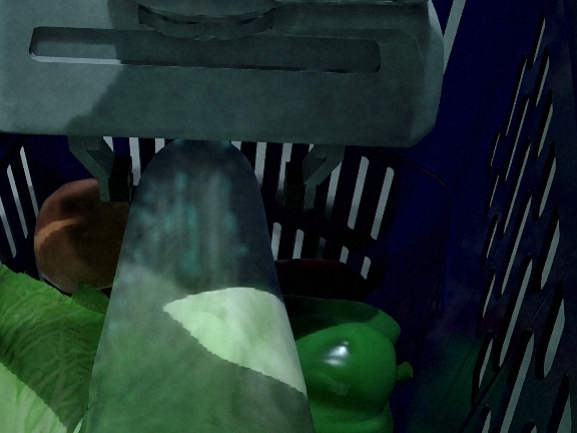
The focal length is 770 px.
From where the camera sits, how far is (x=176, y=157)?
367 mm

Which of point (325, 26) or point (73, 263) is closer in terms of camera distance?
point (325, 26)

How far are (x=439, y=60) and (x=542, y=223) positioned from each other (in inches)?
4.53

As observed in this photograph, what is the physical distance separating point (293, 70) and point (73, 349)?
0.15 meters

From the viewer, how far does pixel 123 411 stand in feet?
0.74

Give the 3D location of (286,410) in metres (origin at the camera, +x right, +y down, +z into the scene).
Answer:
(-0.001, 0.063, 0.252)

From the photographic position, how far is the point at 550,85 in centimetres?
25.1

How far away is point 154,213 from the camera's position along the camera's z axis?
330 millimetres

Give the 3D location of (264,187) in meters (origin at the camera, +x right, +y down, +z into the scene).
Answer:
(-0.014, -0.017, 0.460)

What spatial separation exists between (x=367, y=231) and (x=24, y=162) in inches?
13.75

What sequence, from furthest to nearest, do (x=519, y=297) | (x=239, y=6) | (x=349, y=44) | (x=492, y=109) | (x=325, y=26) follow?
1. (x=519, y=297)
2. (x=492, y=109)
3. (x=349, y=44)
4. (x=325, y=26)
5. (x=239, y=6)

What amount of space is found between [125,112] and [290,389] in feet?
0.46

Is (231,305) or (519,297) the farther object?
(519,297)

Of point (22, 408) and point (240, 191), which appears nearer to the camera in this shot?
point (22, 408)

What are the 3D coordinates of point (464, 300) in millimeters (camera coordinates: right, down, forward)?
(66, 32, 295)

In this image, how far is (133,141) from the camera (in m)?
0.69

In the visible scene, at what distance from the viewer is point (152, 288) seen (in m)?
0.29

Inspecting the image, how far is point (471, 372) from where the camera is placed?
0.25 metres

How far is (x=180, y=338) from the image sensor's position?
260mm

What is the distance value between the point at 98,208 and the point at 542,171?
9.49 inches

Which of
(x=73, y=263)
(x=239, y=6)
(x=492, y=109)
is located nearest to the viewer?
(x=239, y=6)

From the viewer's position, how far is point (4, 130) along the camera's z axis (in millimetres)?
334

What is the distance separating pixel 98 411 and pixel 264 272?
10.1 cm
